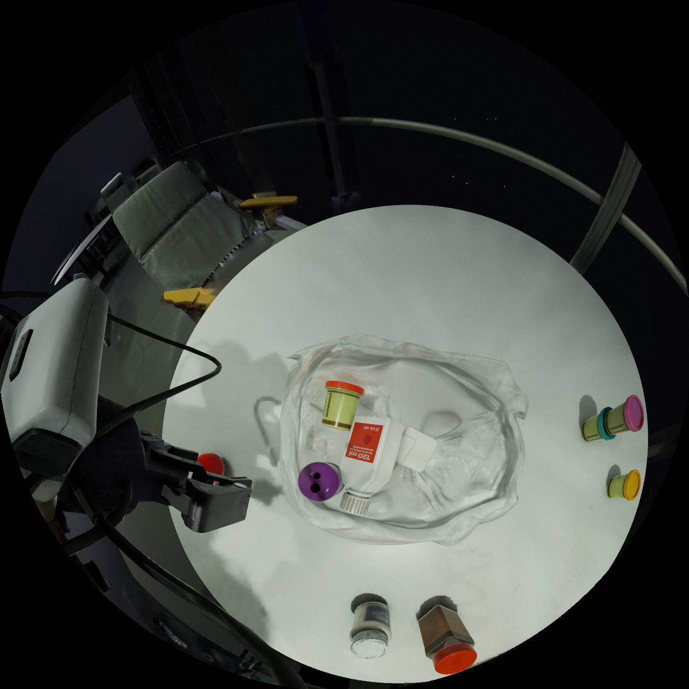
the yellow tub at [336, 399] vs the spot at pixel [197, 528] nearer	The spot at pixel [197, 528].
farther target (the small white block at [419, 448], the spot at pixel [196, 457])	The small white block at [419, 448].
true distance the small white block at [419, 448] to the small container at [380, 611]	22.3cm.
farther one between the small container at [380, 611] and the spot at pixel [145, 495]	The small container at [380, 611].
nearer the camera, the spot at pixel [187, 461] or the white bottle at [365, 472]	The spot at pixel [187, 461].
